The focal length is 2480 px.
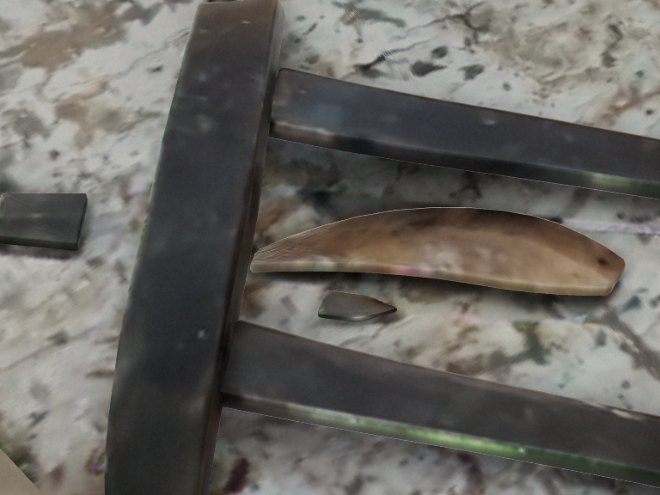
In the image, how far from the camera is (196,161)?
1303 mm

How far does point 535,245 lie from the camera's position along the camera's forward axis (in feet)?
4.398

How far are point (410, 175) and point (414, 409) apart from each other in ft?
0.575

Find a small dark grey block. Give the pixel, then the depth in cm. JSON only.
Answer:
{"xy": [33, 218], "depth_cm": 135.7}

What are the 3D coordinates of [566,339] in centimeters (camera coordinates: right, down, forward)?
(12.6, 4.9, 131.9)

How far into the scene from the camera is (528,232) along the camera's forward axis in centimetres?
134.7

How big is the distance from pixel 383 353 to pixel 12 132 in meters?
0.254

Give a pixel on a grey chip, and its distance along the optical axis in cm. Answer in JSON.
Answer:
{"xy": [353, 307], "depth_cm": 132.7}

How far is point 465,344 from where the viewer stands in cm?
131.8

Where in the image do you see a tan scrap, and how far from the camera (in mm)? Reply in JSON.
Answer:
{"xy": [571, 254], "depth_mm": 1338}

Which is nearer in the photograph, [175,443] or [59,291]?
[175,443]

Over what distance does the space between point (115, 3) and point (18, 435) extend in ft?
0.958

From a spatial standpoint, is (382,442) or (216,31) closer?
(382,442)

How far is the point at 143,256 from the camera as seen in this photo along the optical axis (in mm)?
1269

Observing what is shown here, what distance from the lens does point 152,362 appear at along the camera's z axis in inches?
48.93

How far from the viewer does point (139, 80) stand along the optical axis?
4.654ft

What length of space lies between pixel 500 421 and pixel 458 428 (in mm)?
22

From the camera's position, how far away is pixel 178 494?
1223 mm

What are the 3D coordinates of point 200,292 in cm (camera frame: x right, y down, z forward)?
(-6.6, 2.3, 126.1)
